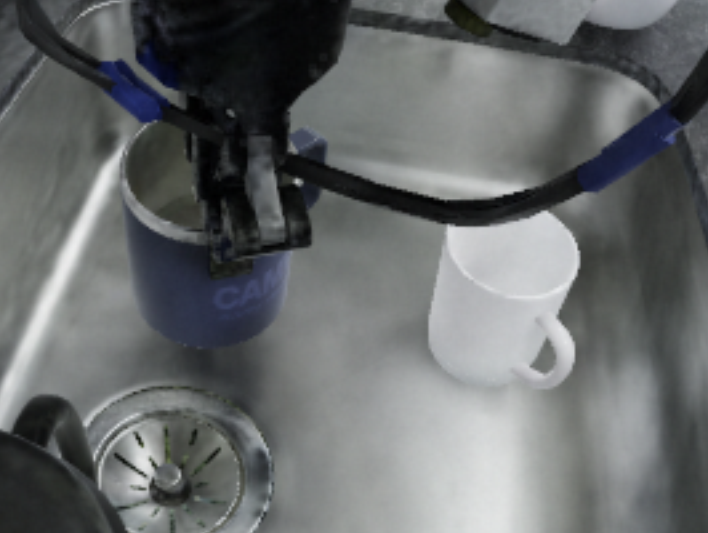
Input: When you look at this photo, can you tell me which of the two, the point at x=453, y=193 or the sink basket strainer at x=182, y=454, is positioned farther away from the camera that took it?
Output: point at x=453, y=193
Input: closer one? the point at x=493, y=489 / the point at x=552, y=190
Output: point at x=552, y=190
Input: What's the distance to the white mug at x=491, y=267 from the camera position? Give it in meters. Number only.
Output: 0.494
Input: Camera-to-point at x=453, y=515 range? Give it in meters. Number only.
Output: 0.413
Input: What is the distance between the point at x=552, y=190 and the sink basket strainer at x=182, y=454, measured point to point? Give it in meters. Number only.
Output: 0.326
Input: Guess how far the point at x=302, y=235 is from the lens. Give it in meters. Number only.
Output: 0.258
